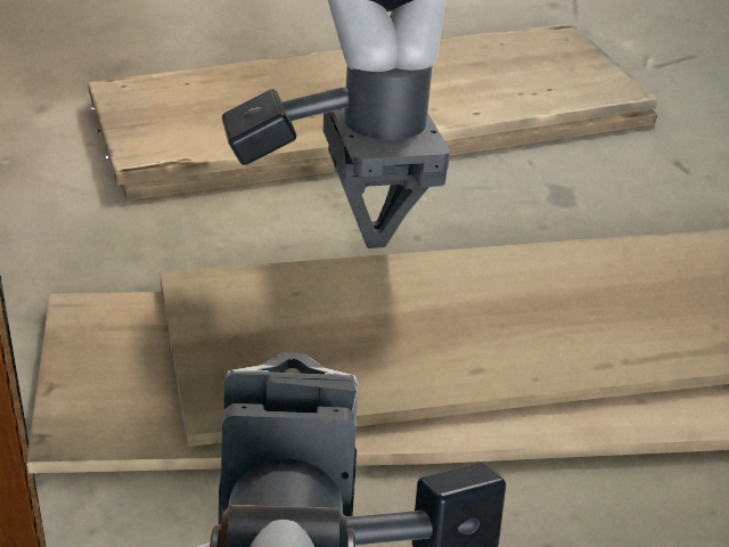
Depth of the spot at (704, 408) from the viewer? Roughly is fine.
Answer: ~73 centimeters
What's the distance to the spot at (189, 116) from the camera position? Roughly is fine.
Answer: ~92 centimeters
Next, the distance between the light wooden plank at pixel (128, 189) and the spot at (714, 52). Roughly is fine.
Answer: ~62 centimeters
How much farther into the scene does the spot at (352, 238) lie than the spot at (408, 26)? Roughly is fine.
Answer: ~14 centimeters
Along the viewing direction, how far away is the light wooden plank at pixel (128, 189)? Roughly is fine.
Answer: ~85 centimeters
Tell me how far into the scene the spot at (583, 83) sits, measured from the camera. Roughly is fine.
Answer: ~101 centimeters
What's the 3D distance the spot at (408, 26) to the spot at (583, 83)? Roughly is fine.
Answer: ~35 centimeters
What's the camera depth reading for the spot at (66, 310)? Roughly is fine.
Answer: ~75 centimeters
